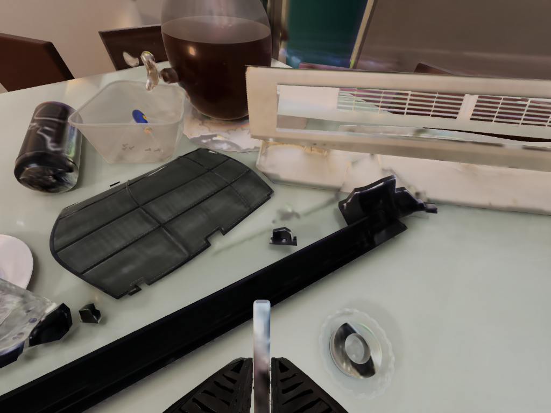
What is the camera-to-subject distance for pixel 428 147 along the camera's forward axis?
0.31 m

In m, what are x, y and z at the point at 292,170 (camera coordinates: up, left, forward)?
(0.078, -0.037, 0.449)

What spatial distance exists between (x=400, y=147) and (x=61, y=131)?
1.943 ft

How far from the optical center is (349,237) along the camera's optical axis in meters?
0.32

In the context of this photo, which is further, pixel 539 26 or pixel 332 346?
pixel 539 26

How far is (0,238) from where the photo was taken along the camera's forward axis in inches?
11.74

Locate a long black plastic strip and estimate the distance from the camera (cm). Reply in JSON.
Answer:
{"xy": [80, 390], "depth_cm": 20.0}

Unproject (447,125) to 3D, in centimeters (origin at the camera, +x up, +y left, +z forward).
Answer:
(19.8, -42.1, 51.0)

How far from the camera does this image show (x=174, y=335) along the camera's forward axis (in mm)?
228

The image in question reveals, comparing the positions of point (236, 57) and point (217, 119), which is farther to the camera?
point (217, 119)

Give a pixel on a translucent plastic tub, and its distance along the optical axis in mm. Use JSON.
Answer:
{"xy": [162, 136], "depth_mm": 402}

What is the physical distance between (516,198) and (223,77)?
66.6 centimetres

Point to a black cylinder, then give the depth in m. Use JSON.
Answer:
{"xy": [58, 170], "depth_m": 0.345}

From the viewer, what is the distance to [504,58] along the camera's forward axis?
1.11 m

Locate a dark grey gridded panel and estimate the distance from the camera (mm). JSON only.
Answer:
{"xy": [92, 230], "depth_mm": 283}

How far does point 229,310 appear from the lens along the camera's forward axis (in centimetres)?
24.9

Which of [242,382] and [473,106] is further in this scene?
[473,106]

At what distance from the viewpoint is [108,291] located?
264 millimetres

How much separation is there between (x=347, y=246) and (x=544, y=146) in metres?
0.48

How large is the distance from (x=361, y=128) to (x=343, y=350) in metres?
0.39

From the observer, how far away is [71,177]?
0.36 m
